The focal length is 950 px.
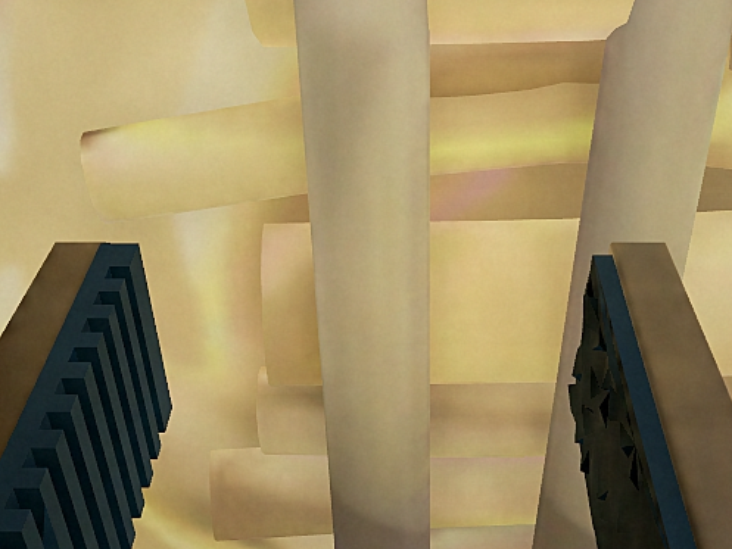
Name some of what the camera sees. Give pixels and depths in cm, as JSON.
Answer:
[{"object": "white cylinder", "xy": [368, 324], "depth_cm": 13.6}]

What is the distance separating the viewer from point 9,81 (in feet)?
0.523

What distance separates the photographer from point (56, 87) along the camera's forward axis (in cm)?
16.0

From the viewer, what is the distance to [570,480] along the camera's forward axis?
15.2cm

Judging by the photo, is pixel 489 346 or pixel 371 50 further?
pixel 489 346

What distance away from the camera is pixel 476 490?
17.8cm

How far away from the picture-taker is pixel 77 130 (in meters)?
0.162

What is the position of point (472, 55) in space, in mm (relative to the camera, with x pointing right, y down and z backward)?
(15, -30, -129)

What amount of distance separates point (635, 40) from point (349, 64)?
35 millimetres

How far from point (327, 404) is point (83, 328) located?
63 mm

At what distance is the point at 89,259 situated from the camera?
0.323 ft

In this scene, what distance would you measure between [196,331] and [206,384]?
12 mm

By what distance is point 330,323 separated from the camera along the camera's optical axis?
138 millimetres

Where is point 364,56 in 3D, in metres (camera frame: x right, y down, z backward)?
(0.000, -0.026, -0.114)

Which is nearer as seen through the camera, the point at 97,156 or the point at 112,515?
the point at 112,515

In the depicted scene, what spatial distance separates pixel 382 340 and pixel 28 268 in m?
0.074

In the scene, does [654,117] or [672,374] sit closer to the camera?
[672,374]

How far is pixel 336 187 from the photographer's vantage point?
4.92 inches
